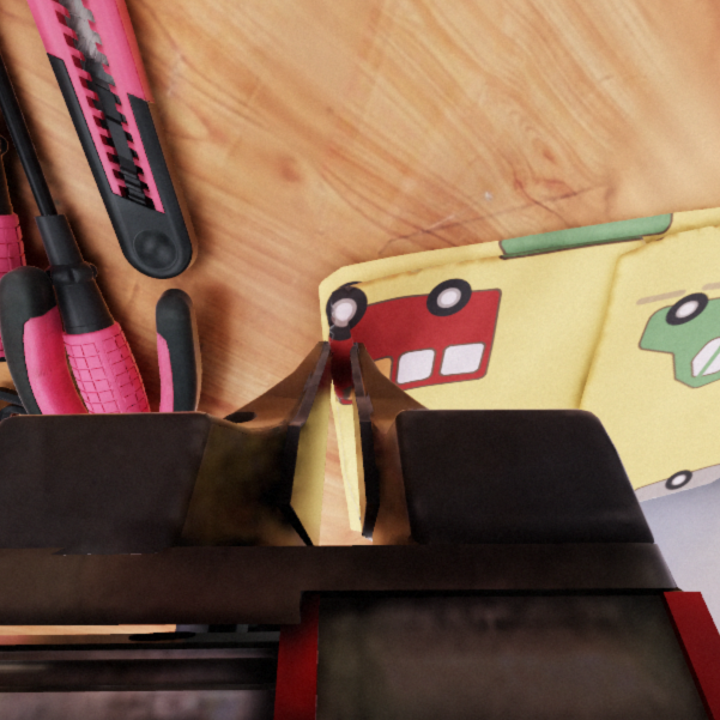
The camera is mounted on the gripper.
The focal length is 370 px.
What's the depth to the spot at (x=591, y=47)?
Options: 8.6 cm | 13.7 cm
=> 13.7 cm
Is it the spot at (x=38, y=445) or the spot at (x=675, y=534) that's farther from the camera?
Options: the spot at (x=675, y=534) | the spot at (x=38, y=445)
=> the spot at (x=675, y=534)
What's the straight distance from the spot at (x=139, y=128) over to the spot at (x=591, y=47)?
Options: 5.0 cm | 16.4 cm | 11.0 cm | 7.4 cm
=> 16.4 cm
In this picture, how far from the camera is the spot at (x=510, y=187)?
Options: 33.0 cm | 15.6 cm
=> 15.6 cm
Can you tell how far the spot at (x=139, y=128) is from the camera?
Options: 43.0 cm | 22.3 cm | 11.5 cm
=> 11.5 cm
